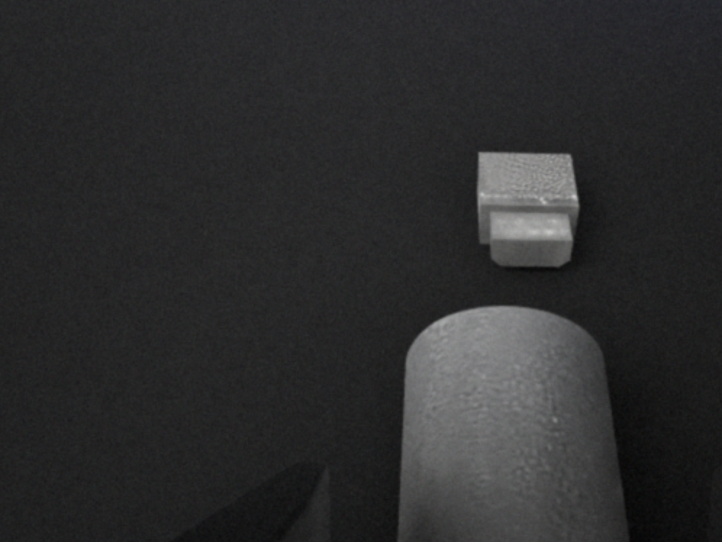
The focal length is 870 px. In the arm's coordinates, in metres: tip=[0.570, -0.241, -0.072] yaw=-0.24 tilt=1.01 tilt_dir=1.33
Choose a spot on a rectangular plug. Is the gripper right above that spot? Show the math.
Rectangular plug: at (535, 190)
Spot straight below the gripper: (514, 533)
Gap right in the image ≈ 0.011 m
Gap up in the image ≈ 0.090 m
Image right, in the arm's axes = (cos(yaw), sin(yaw)) = (cos(-0.24), sin(-0.24)) = (0.971, -0.238)
Image up, in the arm's axes = (-sin(yaw), cos(yaw)) = (0.238, 0.971)
Move = gap right × image right + gap up × image up = 0.011 × (0.971, -0.238) + 0.090 × (0.238, 0.971) = (0.032, 0.085) m
Target = tip + move = (0.570, -0.241) + (0.032, 0.085) = (0.602, -0.156) m
Distance to move = √(0.032² + 0.085²) = 0.091 m
Lined up (within 0.02 m)? 0.091 ≥ 0.02, so no
